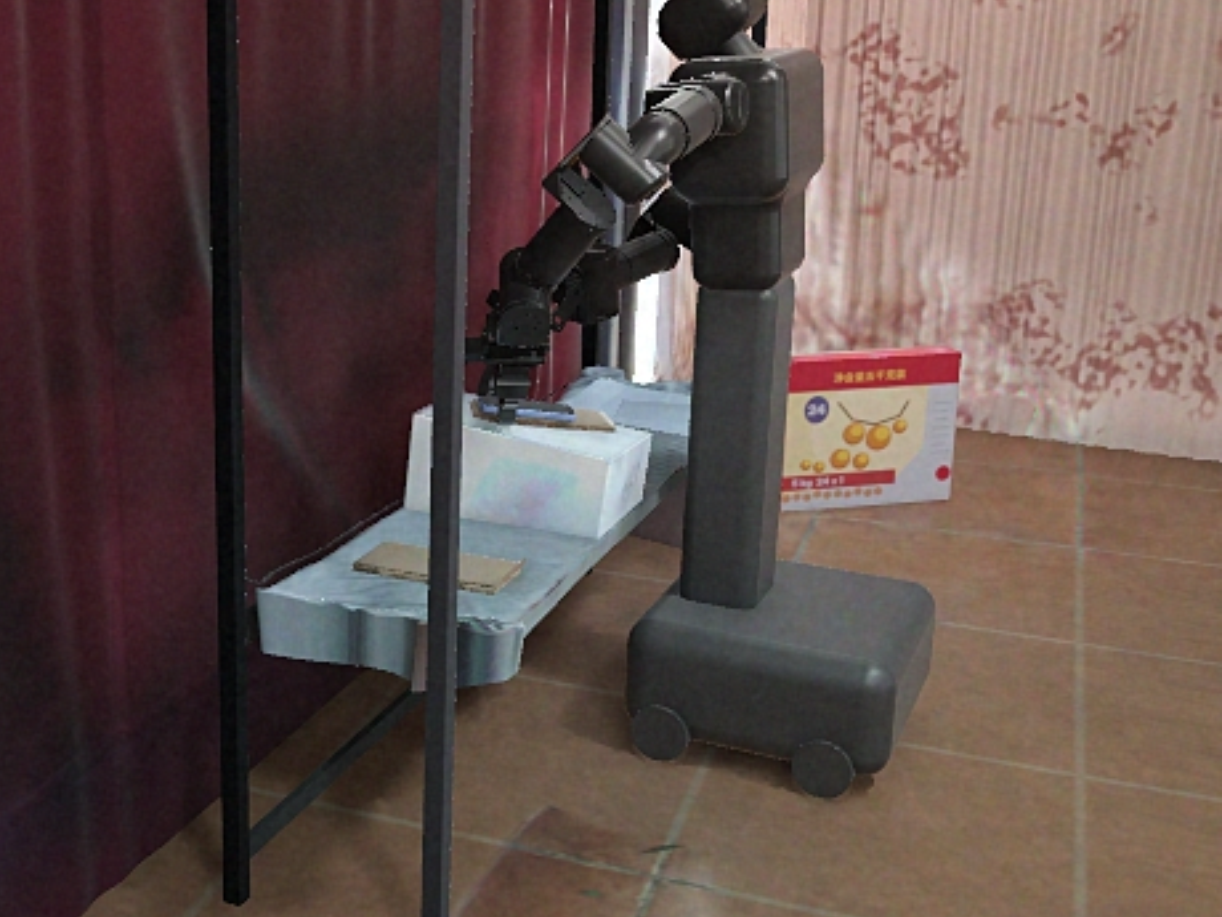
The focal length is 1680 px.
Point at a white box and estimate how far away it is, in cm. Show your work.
Position in the image: (604, 474)
Endpoints: (538, 528), (555, 428)
Apparent size = sqrt((555 - 538)^2 + (528 - 428)^2) = 101 px
Physical size: about 17.2 cm
Depth = focal length * physical size / apparent size = 1680 * 17.2 / 101 = 286.1 cm
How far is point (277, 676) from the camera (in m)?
2.924
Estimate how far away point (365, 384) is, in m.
3.148
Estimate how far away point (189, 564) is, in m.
2.598
